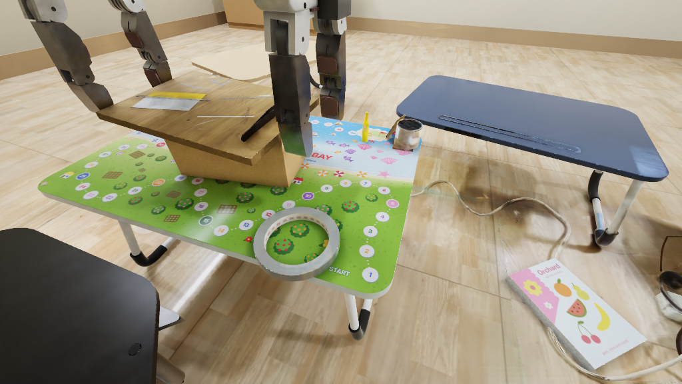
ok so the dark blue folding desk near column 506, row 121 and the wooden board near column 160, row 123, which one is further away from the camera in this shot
The dark blue folding desk.
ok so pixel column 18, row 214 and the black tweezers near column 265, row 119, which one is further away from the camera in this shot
Pixel column 18, row 214.
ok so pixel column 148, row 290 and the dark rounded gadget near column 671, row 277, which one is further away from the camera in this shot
The dark rounded gadget near column 671, row 277.
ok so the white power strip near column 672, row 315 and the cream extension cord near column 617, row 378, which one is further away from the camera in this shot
The white power strip.
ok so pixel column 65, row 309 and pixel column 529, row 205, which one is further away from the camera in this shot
Pixel column 529, row 205.
